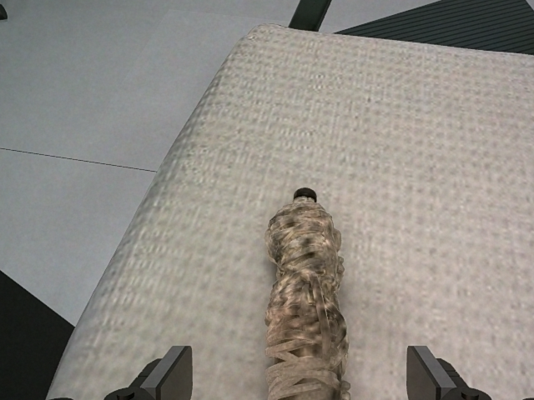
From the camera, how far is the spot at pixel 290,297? Its depth is about 19.7 centimetres.
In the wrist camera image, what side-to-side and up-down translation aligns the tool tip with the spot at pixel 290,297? Go 0.4 centimetres to the left and 2.1 centimetres up.
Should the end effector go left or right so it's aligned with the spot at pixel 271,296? I'd say left.
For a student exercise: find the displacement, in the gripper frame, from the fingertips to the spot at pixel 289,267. 0.5 centimetres to the left, 3.2 centimetres up and 4.0 centimetres forward to reach the spot at pixel 289,267.
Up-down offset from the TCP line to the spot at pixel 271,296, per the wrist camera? Approximately 1.3 centimetres up.
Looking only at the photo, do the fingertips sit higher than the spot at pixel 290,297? No.
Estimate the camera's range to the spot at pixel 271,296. 22.8 centimetres or so.
